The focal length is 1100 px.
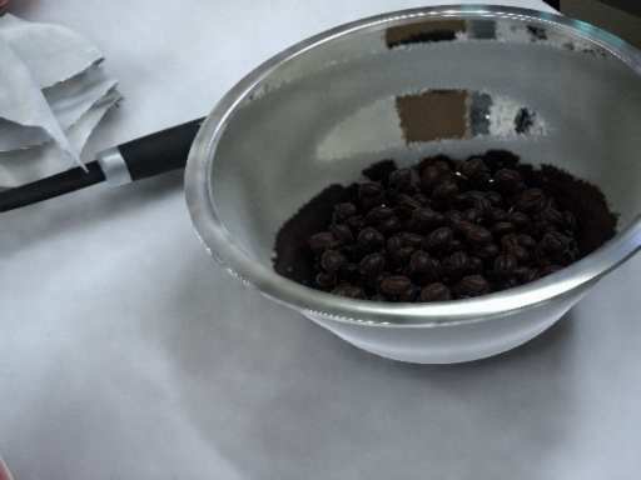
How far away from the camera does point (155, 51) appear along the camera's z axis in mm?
666

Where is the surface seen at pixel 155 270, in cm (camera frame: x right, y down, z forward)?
(-7.8, 1.5, 52.2)

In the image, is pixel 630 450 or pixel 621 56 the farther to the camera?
pixel 621 56

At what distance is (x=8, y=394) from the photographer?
47.8cm

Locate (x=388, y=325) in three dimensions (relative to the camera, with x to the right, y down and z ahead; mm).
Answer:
(23, 29, 370)

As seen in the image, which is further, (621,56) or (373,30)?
(373,30)

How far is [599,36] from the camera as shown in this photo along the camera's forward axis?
0.47m

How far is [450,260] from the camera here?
474mm

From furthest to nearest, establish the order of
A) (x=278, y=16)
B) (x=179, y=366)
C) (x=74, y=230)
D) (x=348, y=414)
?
(x=278, y=16) → (x=74, y=230) → (x=179, y=366) → (x=348, y=414)

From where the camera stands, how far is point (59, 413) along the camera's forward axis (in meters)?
0.47

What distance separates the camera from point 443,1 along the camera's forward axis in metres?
0.66

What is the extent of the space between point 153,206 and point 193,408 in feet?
0.45

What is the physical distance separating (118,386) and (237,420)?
0.06 m

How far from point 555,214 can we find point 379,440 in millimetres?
127

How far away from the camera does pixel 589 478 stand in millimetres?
402

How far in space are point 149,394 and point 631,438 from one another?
19.6 cm

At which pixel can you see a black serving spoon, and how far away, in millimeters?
[135,161], 546 millimeters

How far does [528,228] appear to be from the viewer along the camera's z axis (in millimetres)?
483
